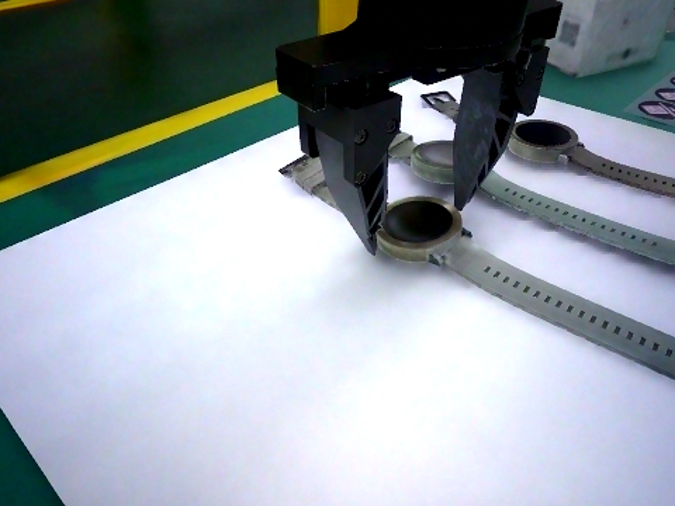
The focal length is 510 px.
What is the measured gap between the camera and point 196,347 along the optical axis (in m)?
0.23

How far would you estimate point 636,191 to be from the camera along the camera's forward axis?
0.31 meters

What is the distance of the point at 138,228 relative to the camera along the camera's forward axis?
29.4 centimetres

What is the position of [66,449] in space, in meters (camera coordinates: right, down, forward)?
(-0.098, 0.071, 0.191)

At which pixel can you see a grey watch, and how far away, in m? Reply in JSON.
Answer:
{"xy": [435, 226], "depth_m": 0.265}

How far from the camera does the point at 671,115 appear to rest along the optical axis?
1.299 ft

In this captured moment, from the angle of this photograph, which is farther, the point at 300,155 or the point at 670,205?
the point at 300,155

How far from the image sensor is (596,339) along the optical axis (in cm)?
21.9

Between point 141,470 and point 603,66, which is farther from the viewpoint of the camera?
point 603,66

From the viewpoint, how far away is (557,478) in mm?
175

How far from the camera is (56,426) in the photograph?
198 millimetres

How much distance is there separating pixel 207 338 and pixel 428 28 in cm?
15.5

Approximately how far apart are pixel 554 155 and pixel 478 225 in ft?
0.29

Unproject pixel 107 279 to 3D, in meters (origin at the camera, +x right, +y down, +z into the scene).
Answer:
(-0.114, 0.013, 0.261)

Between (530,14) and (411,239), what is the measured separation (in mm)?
114

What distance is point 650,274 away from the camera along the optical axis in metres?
0.25

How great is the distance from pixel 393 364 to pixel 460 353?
0.03 meters

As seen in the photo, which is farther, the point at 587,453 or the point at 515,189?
the point at 515,189
